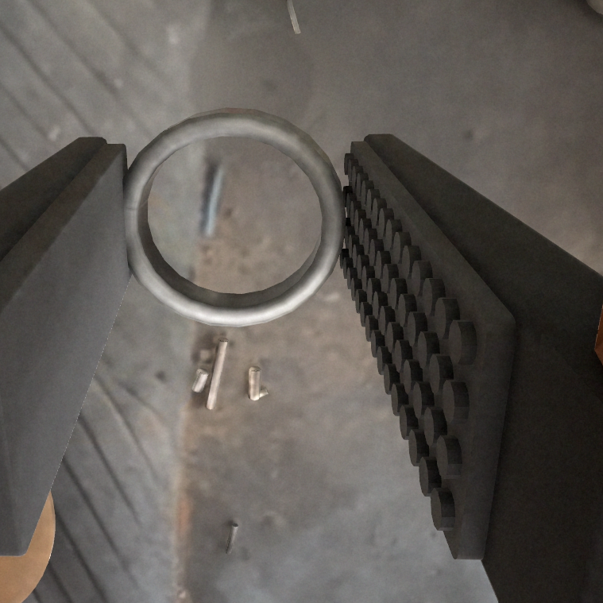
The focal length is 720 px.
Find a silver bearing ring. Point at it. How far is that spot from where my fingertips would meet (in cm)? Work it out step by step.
Where the fingertips would meet: pixel (235, 209), depth: about 10.9 cm
Silver bearing ring: pixel (284, 139), depth: about 9.9 cm
Ahead = object depth - fingertip depth = 9.9 - 10.9 = -1.0 cm
Right of the fingertips: about 0.6 cm
Down from the fingertips: about -0.9 cm
Distance = sqrt(ahead^2 + right^2 + down^2) = sqrt((-1.0)^2 + 0.6^2 + (-0.9)^2) = 1.5 cm
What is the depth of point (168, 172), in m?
0.232
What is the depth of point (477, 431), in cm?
5.0
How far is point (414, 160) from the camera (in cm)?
8.8
